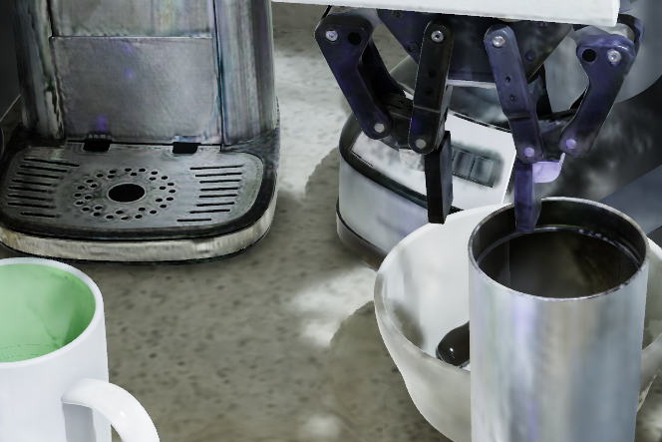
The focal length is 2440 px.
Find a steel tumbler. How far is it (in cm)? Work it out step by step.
Position in the image: (569, 382)
Endpoints: (470, 385), (639, 385)
Span in the image = 639 - 470 = 169 px
Actual span: about 7.6 cm
Distance from the camera = focal length * actual span / span in the image = 2440 * 7.6 / 169 = 109.7 cm
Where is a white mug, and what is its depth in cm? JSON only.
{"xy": [38, 395], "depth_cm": 110.2}
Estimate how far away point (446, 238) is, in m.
1.294
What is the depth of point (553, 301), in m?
1.045
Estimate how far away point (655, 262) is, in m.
1.260
